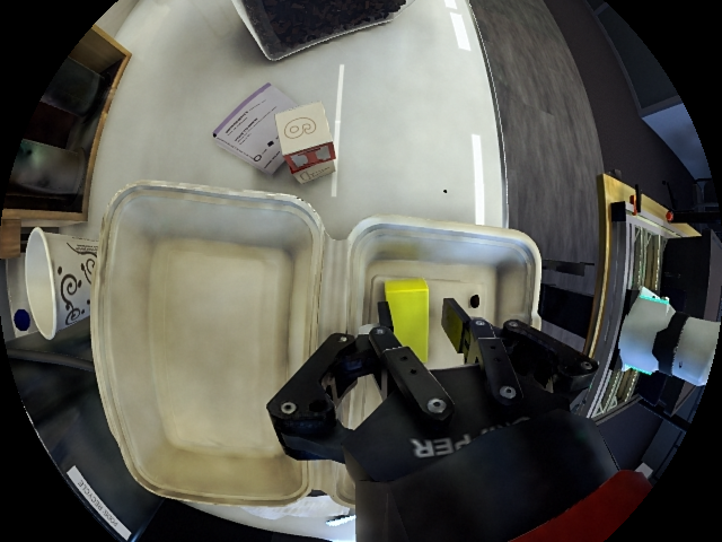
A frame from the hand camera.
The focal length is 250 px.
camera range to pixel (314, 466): 14.5 centimeters.
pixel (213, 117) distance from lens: 17.6 centimeters.
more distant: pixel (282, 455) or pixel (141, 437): Pixel (282, 455).
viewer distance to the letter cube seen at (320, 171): 17.2 centimeters.
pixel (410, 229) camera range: 15.8 centimeters.
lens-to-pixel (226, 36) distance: 16.4 centimeters.
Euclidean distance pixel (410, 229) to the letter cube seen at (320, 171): 7.8 centimeters.
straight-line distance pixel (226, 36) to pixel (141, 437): 39.6 centimeters.
